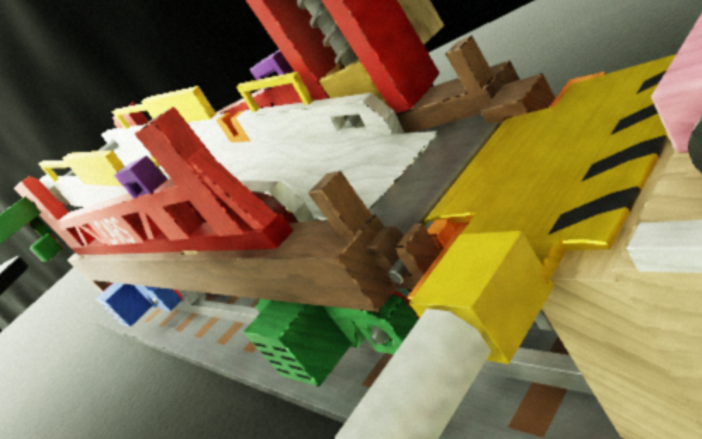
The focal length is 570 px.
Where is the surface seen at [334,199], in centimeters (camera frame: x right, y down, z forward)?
(-0.4, -0.5, 13.5)

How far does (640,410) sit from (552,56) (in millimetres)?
278

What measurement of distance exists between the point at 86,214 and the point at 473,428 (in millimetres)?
212

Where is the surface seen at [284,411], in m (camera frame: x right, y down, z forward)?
(-0.024, 0.070, 0.209)

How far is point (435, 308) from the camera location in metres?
0.09

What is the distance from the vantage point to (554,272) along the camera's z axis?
101 millimetres

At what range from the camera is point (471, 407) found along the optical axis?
15.2 cm

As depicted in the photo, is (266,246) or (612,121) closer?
(612,121)

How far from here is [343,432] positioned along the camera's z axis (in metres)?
0.08

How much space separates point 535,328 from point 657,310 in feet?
0.24

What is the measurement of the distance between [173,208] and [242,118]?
0.07m

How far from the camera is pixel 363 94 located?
0.20 m

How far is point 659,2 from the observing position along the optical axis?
0.32 m

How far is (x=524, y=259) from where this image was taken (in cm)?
9.6

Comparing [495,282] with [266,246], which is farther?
[266,246]

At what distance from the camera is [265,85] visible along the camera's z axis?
0.753 ft

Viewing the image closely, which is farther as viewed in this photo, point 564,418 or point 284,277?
point 284,277
